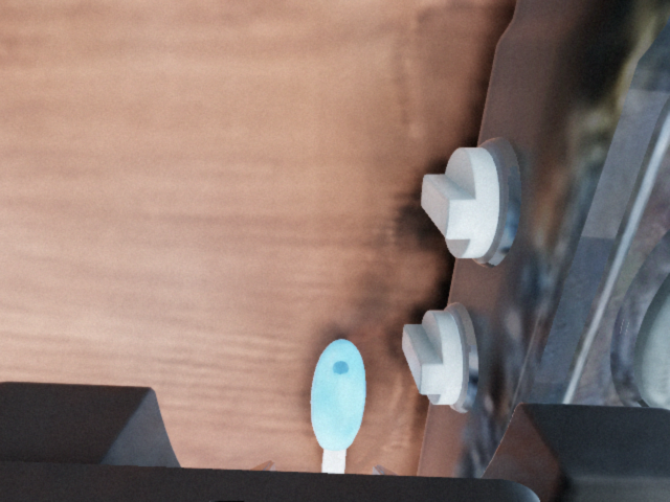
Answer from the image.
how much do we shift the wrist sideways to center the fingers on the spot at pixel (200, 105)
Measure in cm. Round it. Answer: Left by 3 centimetres.
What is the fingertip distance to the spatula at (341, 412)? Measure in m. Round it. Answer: Approx. 0.02 metres.
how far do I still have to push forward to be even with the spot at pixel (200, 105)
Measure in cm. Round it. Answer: Approx. 1 centimetre.
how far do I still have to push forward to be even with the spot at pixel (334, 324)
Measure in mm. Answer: Approx. 17 millimetres.
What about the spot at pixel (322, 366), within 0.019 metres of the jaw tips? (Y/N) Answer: N.
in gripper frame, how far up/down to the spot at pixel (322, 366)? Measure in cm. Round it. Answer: The gripper should go 4 centimetres up.
